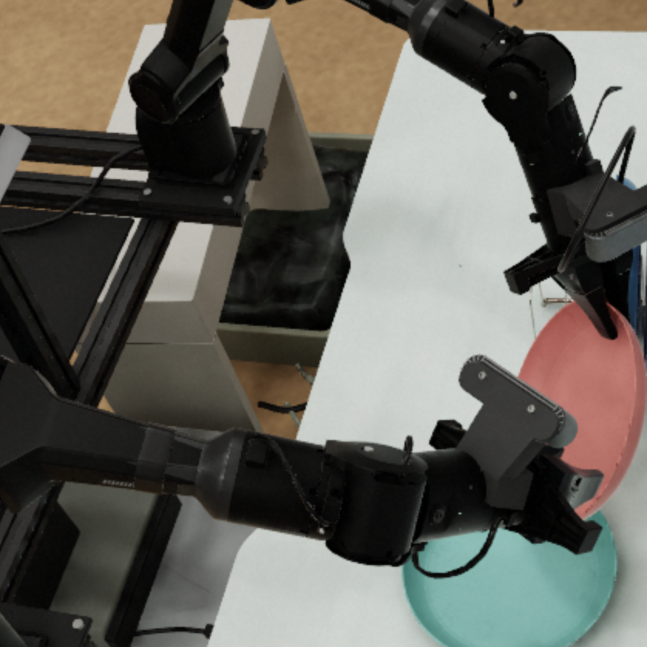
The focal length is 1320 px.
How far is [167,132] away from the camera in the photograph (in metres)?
1.407

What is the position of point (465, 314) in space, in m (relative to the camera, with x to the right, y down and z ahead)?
(0.155, -0.010, 1.425)

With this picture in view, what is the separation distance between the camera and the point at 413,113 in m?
1.633

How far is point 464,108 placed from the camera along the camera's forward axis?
1.619m

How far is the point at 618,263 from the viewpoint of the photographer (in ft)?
3.487

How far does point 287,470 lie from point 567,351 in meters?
0.470

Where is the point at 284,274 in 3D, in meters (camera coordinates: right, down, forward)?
(-0.069, -0.091, 2.429)

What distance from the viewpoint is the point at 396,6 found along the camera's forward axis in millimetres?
1055

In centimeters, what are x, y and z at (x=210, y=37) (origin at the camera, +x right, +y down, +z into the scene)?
(-10.8, -27.7, 128.5)

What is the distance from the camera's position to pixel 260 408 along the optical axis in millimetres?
2383

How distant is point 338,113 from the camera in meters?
2.810

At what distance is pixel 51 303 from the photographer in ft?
4.736

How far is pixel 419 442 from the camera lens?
1.339m

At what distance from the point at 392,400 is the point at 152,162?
37.4cm
